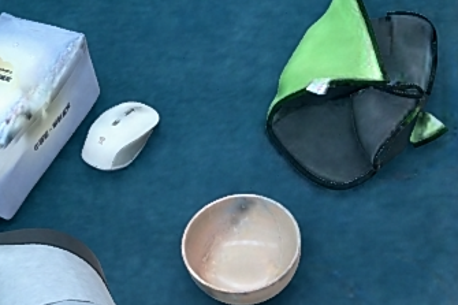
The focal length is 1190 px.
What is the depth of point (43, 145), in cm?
127.7
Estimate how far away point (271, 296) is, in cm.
116.5
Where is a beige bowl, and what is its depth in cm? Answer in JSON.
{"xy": [244, 234], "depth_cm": 123.0}
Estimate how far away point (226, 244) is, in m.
1.227
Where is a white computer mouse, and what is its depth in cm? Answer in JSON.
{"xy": [119, 126], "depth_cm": 130.1}
